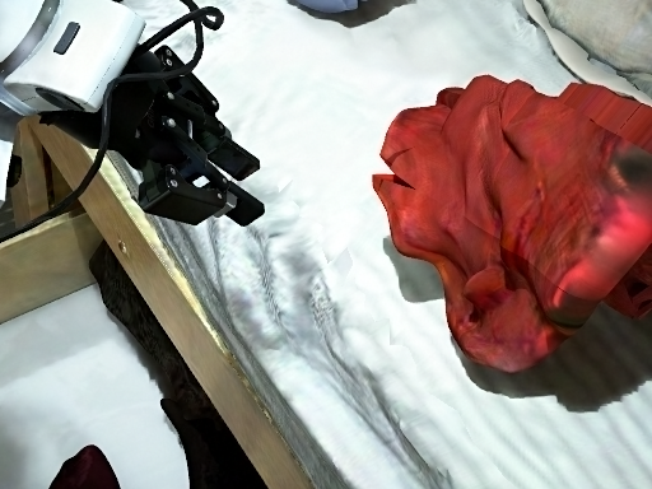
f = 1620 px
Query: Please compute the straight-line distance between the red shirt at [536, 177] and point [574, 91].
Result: Best guess: 0.09 meters.
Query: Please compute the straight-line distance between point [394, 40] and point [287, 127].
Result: Best guess: 0.14 meters.
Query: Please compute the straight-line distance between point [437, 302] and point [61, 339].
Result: Best guess: 0.82 meters.
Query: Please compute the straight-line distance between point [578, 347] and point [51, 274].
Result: Best guess: 0.91 meters.
